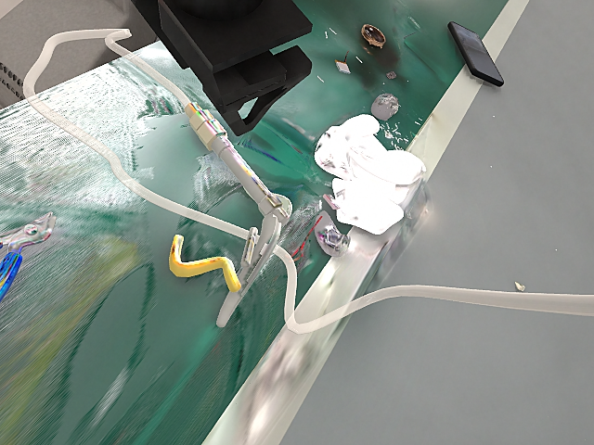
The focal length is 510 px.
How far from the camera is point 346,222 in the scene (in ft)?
1.781

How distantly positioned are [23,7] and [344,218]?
0.858 meters

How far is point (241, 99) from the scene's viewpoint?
294 millimetres

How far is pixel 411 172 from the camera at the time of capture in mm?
652

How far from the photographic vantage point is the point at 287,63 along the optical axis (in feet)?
1.020

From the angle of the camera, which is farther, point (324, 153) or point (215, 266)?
point (324, 153)

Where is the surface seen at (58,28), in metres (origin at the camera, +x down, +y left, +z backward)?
(-0.384, 0.472, -1.006)

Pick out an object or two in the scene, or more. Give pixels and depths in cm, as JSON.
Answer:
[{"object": "white cloth", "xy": [358, 169], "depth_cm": 61.9}, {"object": "black smartphone", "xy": [484, 71], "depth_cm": 95.4}, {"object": "jointed light grey tube", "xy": [202, 120], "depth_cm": 50.4}, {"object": "crumpled wrapper", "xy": [329, 238], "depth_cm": 52.0}]

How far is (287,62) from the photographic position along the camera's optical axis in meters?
0.311

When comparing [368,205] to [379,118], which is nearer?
[368,205]

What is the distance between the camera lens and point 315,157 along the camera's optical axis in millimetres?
587

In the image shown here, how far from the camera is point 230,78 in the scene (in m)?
0.285

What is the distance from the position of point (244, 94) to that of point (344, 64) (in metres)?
0.486

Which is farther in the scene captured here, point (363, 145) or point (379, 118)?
point (379, 118)

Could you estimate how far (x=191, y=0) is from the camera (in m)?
0.270

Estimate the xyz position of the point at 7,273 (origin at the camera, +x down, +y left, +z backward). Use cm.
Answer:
(3.4, 19.3, -34.0)

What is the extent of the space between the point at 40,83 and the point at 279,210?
74.8 cm

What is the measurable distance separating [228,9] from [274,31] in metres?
0.027
